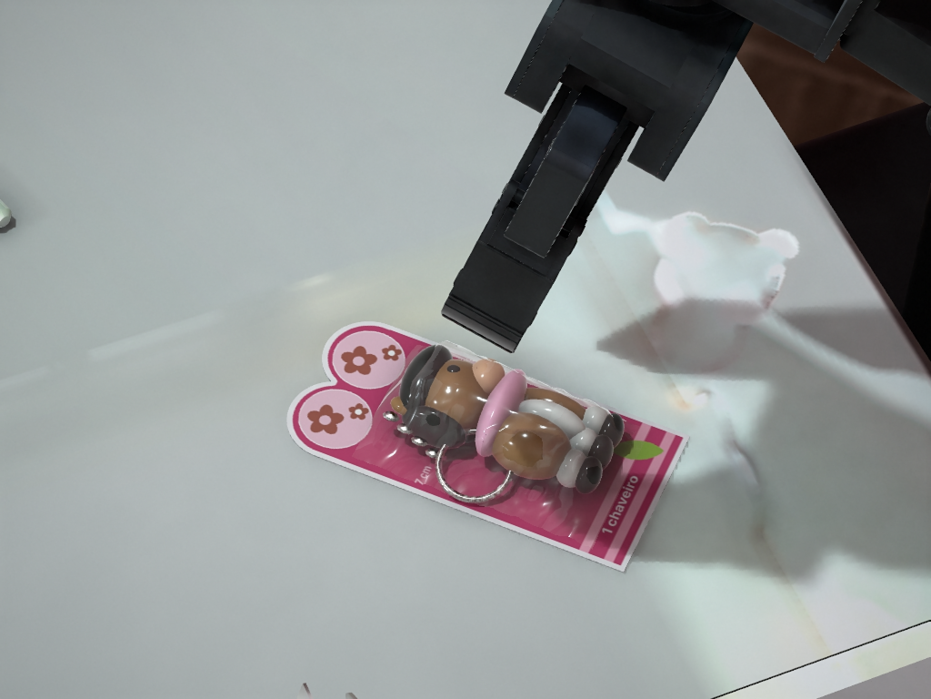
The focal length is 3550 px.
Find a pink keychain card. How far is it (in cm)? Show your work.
Pixel: (573, 455)
Edge pixels: (328, 378), (657, 502)
Apparent span = √((657 - 328)² + (502 - 378)²) = 352 px
Real span ≈ 12.3 cm
Distance from the camera = focal length · real span / apparent span = 3550 · 12.3 / 352 = 124.0 cm
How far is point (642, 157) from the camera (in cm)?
102.3
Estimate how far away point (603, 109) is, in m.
1.023
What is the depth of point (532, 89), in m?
1.021
